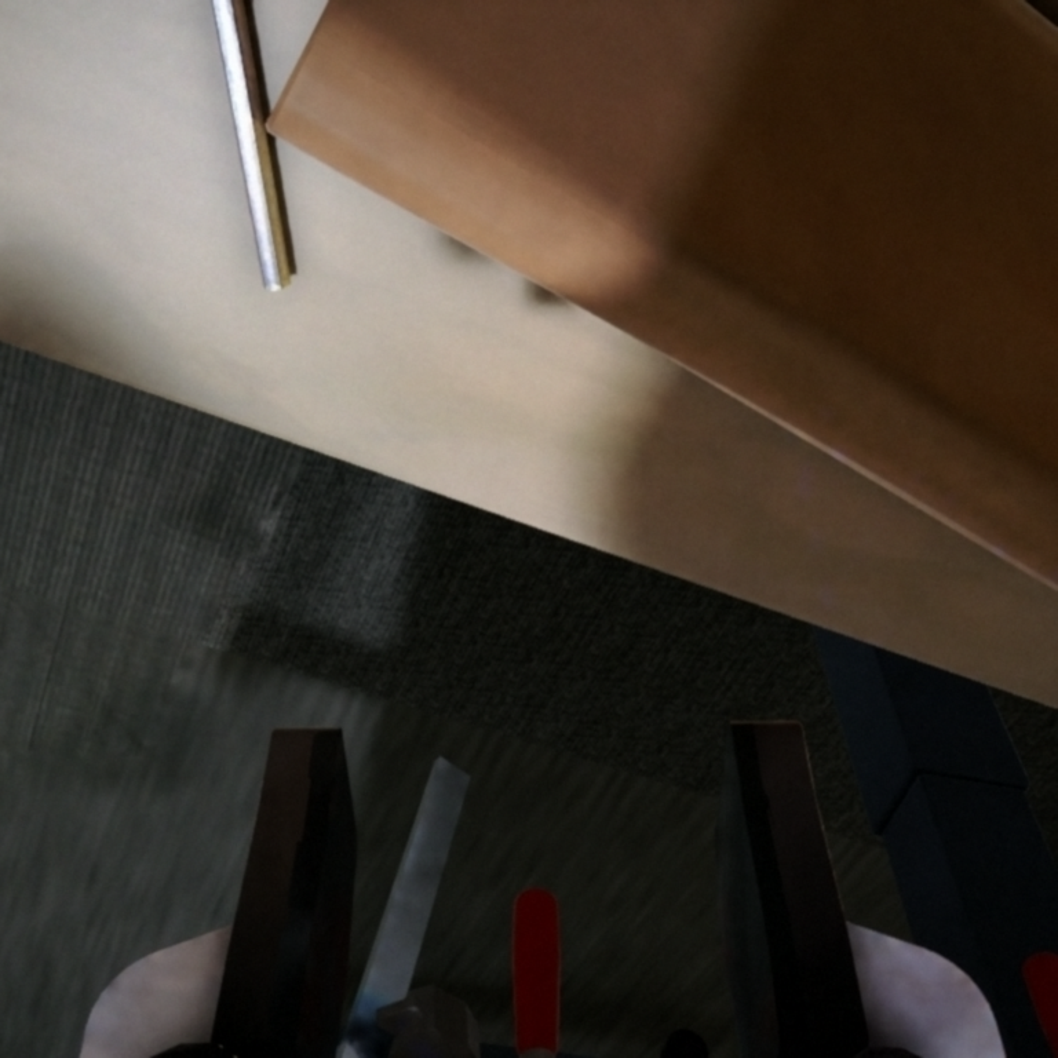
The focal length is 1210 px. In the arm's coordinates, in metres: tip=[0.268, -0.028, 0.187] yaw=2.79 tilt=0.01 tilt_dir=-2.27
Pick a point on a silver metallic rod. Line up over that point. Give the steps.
Silver metallic rod: at (236, 18)
Going straight down, the gripper lands at: (533, 377)
Offset right in the picture ≈ -0.042 m
Offset up in the picture ≈ 0.060 m
Picture right, in the arm's axes = (cos(yaw), sin(yaw)) = (cos(2.79), sin(2.79)) = (-0.939, 0.344)
Picture up, in the arm's axes = (-sin(yaw), cos(yaw)) = (-0.344, -0.939)
Move = offset right × picture right + offset up × picture up = -0.042 × (-0.939, 0.344) + 0.060 × (-0.344, -0.939) = (0.019, -0.071) m
Target = tip + move = (0.268, -0.028) + (0.019, -0.071) = (0.287, -0.099) m
Distance to move = √(0.019² + (-0.071)²) = 0.073 m
Already lined up (within 0.02 m)? 0.073 ≥ 0.02, so no
